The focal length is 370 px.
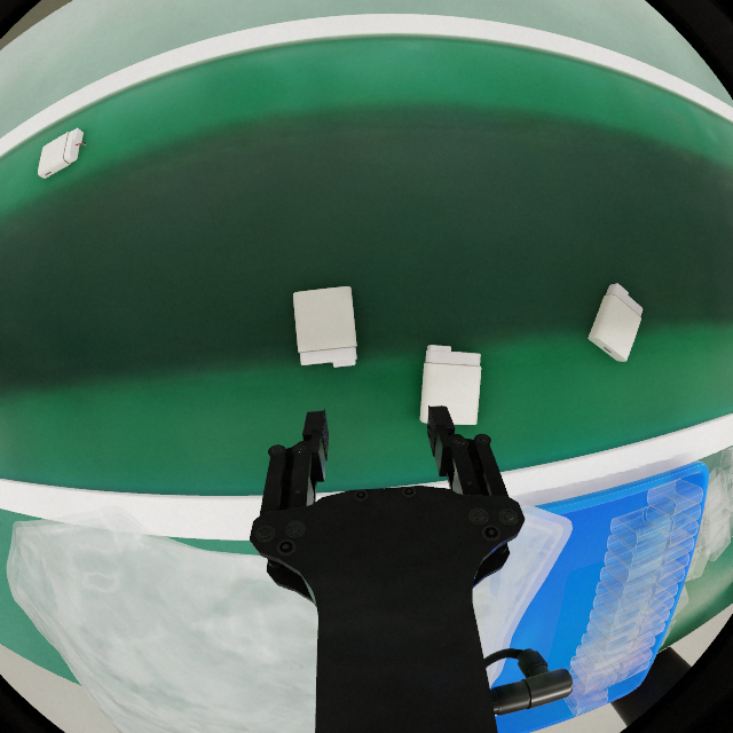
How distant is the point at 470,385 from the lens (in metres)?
0.244

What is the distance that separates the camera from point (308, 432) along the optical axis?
0.155 meters

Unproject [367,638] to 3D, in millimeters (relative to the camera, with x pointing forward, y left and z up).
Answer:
(76, 0, -70)

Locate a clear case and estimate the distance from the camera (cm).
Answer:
[608,616], 24.0 cm

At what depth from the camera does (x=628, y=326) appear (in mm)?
245

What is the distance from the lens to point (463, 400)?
0.801 feet

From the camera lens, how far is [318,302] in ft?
0.791

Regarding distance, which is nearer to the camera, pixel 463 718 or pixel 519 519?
pixel 463 718

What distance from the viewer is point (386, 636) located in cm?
7.6

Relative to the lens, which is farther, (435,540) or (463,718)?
(435,540)

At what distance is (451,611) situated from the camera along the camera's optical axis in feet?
0.266

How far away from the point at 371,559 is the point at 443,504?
0.031m

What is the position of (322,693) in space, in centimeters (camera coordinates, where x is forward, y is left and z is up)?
(6.2, 1.1, -7.9)

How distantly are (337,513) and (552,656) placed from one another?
36.6 centimetres

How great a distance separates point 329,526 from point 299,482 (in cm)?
2.6

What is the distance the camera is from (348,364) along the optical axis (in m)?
0.245

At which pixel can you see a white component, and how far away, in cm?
(324, 306), 24.1 cm

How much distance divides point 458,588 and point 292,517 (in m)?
0.058

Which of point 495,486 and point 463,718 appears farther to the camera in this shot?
point 495,486
